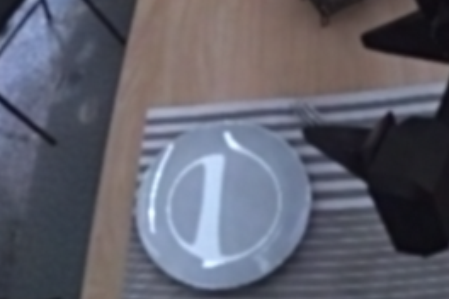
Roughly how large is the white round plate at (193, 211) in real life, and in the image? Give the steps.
True size ≈ 20.2 cm
Edges: (160, 268), (285, 142)
Size in pixels = √((285 - 160)² + (268 - 142)²) = 177 px
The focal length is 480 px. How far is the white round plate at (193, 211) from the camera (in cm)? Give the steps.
Depth = focal length · true size / size in pixels = 480 · 20.2 / 177 = 54.8 cm
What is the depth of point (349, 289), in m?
0.456
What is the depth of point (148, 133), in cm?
62.4
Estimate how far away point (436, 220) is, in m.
0.183
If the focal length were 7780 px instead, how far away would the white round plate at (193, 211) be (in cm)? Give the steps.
Depth = focal length · true size / size in pixels = 7780 · 20.2 / 177 = 887.9 cm
